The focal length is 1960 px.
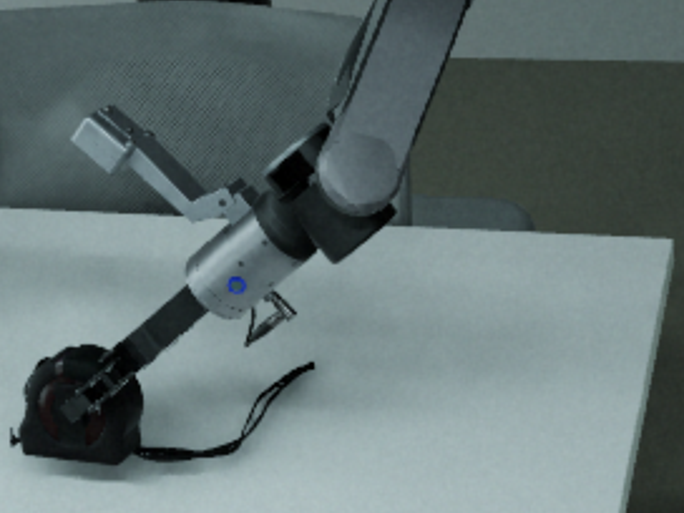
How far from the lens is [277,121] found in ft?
5.579

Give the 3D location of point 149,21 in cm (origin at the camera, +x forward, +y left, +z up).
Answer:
(171.9, 16.9, 20.6)

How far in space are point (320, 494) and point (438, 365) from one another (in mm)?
152

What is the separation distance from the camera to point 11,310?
167.7 cm

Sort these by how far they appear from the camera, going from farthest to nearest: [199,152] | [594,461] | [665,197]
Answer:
1. [665,197]
2. [199,152]
3. [594,461]

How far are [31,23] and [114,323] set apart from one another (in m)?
0.296

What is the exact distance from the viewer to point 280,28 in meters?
1.673

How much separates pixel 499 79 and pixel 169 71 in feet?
4.459

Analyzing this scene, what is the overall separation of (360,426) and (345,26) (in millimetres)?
350

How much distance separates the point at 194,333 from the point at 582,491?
1.211 feet

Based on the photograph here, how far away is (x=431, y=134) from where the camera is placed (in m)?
2.955

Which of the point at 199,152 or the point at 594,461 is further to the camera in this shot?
the point at 199,152

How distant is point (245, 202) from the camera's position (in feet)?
4.522

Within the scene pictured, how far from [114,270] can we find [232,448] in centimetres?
26.4

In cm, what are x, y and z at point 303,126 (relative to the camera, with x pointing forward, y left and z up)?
(169.1, 3.4, 11.1)

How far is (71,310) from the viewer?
5.458 feet

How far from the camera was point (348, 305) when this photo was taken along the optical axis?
1610 mm

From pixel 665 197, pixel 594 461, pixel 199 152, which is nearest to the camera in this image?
pixel 594 461

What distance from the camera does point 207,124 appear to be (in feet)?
5.680

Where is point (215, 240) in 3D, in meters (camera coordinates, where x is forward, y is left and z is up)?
(1.396, 0.091, 0.012)

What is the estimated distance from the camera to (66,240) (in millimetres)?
1733
